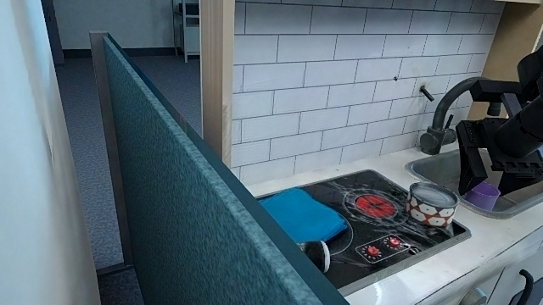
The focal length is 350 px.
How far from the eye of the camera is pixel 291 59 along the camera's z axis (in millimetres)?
477

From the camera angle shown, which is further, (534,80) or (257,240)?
(534,80)

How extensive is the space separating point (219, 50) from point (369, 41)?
277mm

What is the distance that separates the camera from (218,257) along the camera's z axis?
0.966ft

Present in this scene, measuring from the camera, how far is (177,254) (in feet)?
1.488

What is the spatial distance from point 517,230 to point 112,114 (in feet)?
3.083

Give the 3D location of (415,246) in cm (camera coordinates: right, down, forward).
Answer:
(17.6, 11.5, 42.4)

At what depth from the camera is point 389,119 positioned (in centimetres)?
63.2

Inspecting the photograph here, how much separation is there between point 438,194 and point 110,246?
1.193 meters

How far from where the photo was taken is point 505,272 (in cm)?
46.7

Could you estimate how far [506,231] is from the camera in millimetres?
471

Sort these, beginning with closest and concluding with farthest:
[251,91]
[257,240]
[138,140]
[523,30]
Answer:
1. [257,240]
2. [251,91]
3. [138,140]
4. [523,30]

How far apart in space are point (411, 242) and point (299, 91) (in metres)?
0.253

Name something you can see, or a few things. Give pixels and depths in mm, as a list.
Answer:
- patterned bowl [426,215]: 460 mm

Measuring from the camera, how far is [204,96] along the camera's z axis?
42.4 centimetres

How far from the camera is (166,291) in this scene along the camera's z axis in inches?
23.50

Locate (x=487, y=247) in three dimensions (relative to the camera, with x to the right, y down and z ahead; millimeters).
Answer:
(272, 120, 438)

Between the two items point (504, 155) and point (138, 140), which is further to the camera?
point (138, 140)
